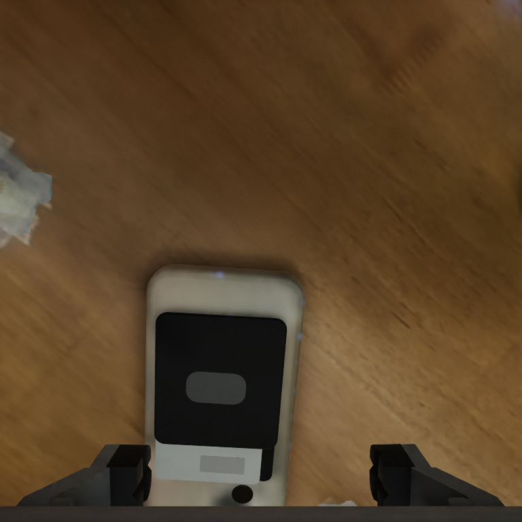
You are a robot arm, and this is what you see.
I need to center on the point at (520, 47). Shift left or right?
(1) left (2) right
(2)
From the tips of the fingers, how far forward along the approach axis is the point at (520, 47)?
(1) 16.8 cm (2) 4.8 cm (3) 9.0 cm
(2)
What is the Euclidean distance from the gripper fingertips to the point at (147, 24)?
(1) 67.2 cm (2) 34.6 cm (3) 130.4 cm (4) 17.8 cm
(4)
What is the lateral distance, with direction, from the gripper tips to the point at (315, 505)?
(1) right 3.0 cm (2) left 3.0 cm
(1)
As viewed from the wrist camera, by how much is the point at (520, 47) above or below the gripper's line?
(1) up 15.6 cm (2) down 15.6 cm
(1)
To get the point at (315, 505) straight ahead of the gripper, up or down in its camera view?
(1) up (2) down
(2)
